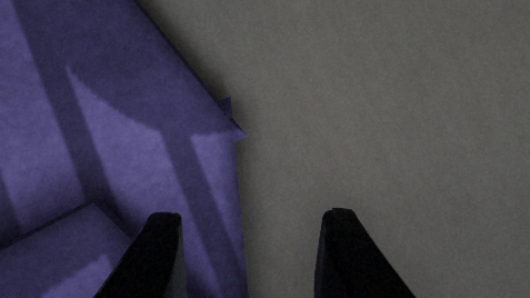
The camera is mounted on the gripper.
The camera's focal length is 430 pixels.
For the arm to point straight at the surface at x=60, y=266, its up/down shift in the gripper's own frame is 0.024 m down.
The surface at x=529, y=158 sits 0.095 m from the gripper's fingertips.
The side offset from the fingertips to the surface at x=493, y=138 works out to 0.073 m right.
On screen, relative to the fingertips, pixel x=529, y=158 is higher.
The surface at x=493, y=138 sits 0.127 m from the camera.
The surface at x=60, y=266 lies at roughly 0.112 m from the camera.
